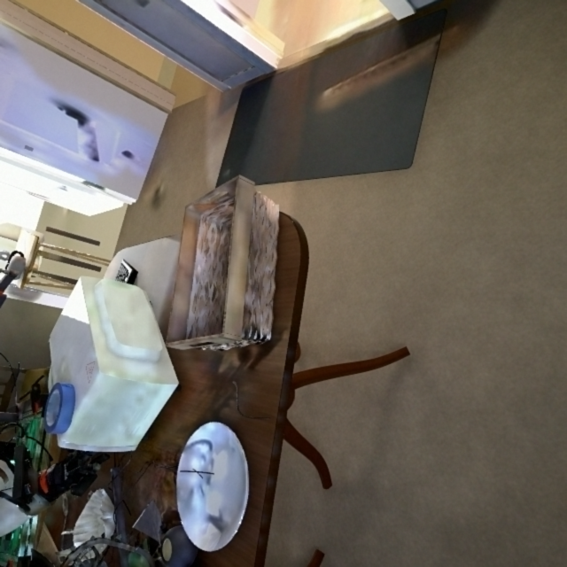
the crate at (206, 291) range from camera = 100.2 cm
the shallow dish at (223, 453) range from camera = 89.4 cm
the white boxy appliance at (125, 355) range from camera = 101.5 cm
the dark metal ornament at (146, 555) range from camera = 93.7 cm
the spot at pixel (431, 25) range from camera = 180.4 cm
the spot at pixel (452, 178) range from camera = 157.2 cm
